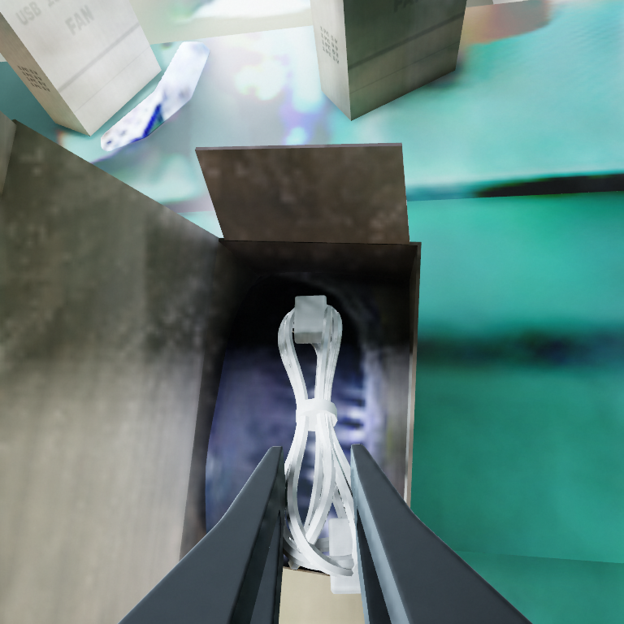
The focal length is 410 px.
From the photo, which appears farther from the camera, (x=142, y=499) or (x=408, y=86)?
(x=408, y=86)

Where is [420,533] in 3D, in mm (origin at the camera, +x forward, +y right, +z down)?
(67, 17, 36)

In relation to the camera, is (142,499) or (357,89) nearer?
(142,499)

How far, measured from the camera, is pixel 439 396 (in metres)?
0.424

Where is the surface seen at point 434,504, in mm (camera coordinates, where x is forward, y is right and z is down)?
(379, 112, 176)

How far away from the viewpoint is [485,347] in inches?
17.37

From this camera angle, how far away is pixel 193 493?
187mm

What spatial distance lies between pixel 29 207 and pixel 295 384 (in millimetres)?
93

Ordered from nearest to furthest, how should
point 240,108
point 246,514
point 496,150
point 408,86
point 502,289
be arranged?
1. point 246,514
2. point 502,289
3. point 496,150
4. point 408,86
5. point 240,108

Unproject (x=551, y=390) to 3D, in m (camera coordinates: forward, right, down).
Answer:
(0.411, 0.238, 0.078)

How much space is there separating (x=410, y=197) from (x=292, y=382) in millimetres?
471

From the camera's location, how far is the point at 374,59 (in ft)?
1.892

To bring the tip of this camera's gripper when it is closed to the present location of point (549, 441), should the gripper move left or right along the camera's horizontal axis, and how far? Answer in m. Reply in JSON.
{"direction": "right", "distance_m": 0.222}

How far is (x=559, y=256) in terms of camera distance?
0.480m

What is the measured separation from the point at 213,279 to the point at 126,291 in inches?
2.02

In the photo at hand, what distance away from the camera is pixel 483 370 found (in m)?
0.430

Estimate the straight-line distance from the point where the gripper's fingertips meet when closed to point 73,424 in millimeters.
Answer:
79

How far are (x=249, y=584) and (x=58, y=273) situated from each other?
10.6 cm

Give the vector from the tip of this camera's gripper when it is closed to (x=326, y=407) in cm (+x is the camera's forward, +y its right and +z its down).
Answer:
(1.6, 0.3, -1.1)

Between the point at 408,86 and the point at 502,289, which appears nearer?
the point at 502,289

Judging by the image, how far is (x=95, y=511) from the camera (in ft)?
0.451

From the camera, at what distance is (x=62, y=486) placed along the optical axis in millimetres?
127

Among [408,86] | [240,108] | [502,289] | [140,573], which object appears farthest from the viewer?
[240,108]

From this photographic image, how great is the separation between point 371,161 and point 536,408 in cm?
35.9

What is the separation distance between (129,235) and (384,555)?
13.2 centimetres

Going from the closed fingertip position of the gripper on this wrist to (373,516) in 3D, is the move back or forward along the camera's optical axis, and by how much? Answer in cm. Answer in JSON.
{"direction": "back", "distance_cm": 3.6}

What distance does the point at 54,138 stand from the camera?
727 mm
